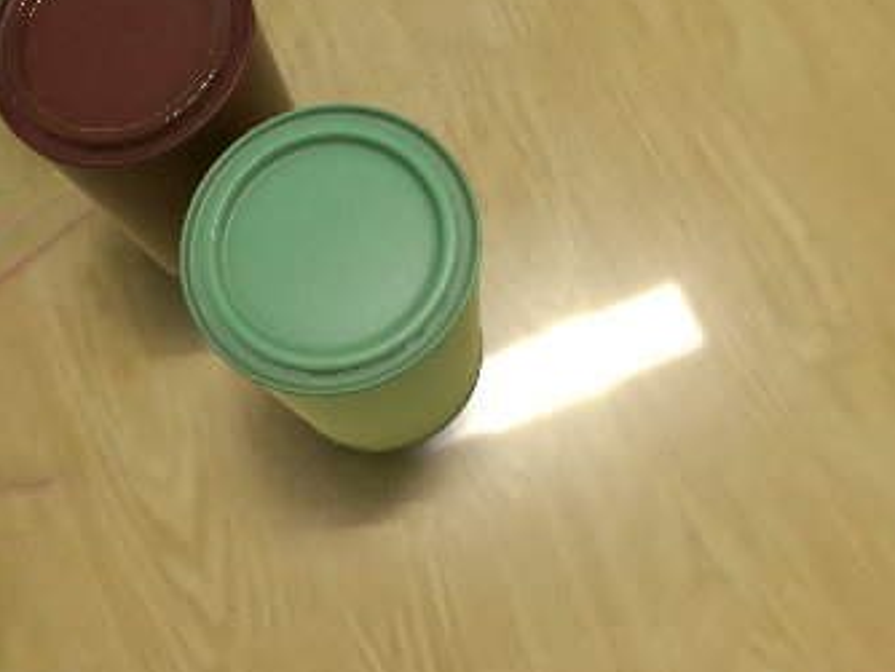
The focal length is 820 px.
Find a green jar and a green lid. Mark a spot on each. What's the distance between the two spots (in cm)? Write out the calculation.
Green jar: pixel (371, 408), depth ≈ 30.0 cm
Green lid: pixel (322, 250), depth ≈ 27.6 cm
Offset across the image ≈ 5.5 cm
Depth offset = 30.0 - 27.6 = 2.4 cm
Total distance = √(offset across the image² + depth offset²) = √(5.5² + 2.4²) = 6.0 cm
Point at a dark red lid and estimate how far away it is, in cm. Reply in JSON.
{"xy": [92, 14], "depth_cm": 30.3}
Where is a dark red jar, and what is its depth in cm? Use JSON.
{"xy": [247, 97], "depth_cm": 30.3}
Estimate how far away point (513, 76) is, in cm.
42.8
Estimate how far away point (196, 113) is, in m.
0.29
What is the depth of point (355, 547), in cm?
39.7
